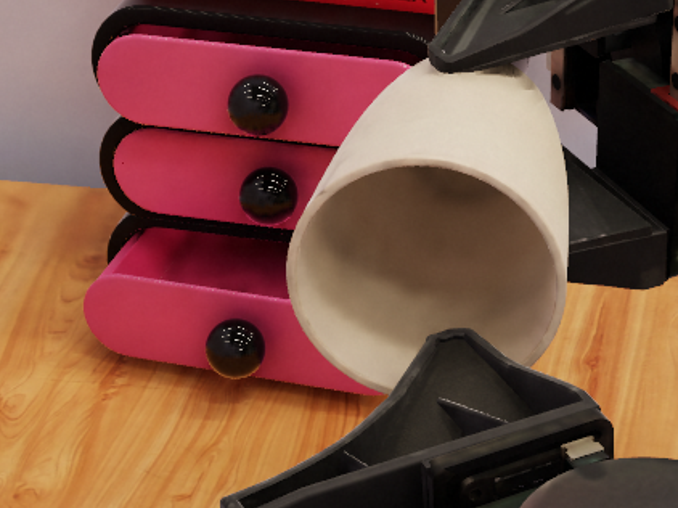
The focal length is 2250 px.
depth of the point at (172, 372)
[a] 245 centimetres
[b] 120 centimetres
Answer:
[b] 120 centimetres
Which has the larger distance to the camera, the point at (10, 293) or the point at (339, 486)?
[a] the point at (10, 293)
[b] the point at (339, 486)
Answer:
[a] the point at (10, 293)
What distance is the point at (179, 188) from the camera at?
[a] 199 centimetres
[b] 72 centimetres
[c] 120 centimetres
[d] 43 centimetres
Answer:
[c] 120 centimetres
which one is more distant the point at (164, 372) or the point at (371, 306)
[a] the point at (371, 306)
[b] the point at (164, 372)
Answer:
[b] the point at (164, 372)
